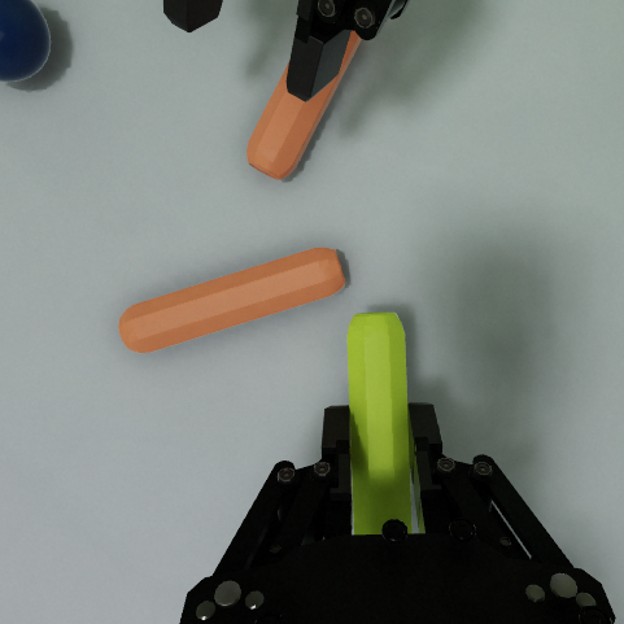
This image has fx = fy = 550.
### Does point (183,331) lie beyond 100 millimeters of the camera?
Yes

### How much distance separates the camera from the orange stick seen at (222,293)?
20.0 centimeters

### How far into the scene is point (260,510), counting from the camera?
14.6 centimeters

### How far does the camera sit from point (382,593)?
12.0 centimeters

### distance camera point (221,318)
20.2 centimeters

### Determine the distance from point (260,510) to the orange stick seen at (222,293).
8.2 centimeters

